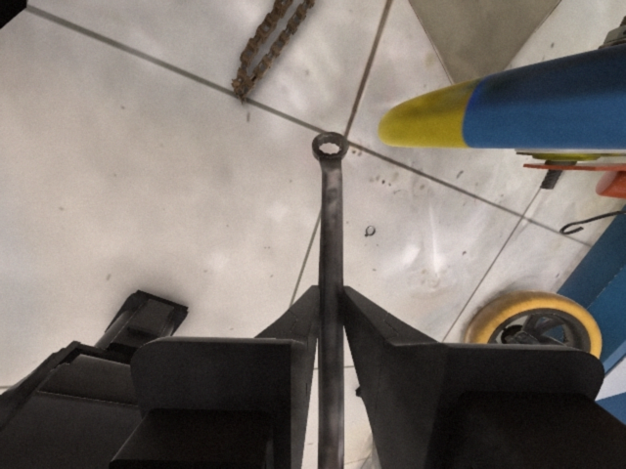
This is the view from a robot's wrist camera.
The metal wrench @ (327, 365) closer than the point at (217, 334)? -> yes
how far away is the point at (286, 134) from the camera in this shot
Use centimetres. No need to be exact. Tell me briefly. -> From where the picture was taken, the point at (286, 134) is about 21 cm away.
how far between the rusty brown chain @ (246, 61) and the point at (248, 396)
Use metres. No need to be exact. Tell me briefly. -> Straight-line distance, the rusty brown chain @ (246, 61) to the point at (248, 396): 0.24 m.
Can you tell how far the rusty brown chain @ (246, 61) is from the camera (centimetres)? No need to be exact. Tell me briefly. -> Seen from the camera, the rusty brown chain @ (246, 61) lies at a depth of 17 cm.
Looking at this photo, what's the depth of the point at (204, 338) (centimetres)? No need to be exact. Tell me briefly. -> The z-distance from the camera to the point at (204, 338) is 3 cm.
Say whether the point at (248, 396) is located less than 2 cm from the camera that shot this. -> no
